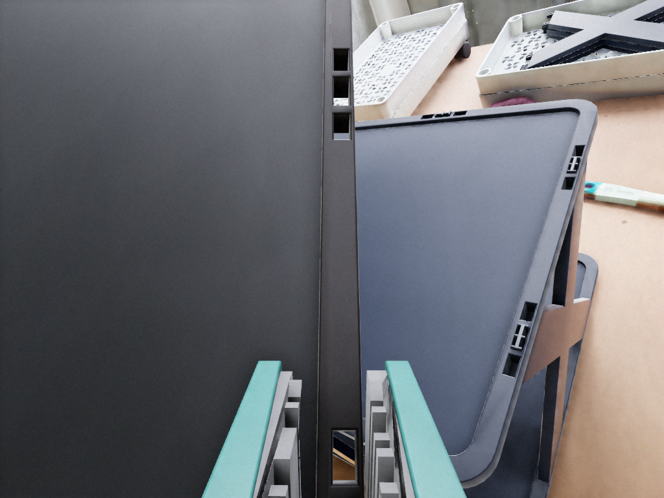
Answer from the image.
### dist point (528, 89) to the paintbrush @ (594, 190) in centimeters?
Point (528, 89) and the paintbrush @ (594, 190) are 20.1 centimeters apart.

### What's the depth of the dark x-shaped support @ (571, 55) in this frame in centimeters?
From the viewpoint of this photo, the dark x-shaped support @ (571, 55) is 52.0 centimeters away.

### The paintbrush @ (594, 190) vs the white tray @ (441, 17): is the first one nearer the camera? Return a boolean.
true

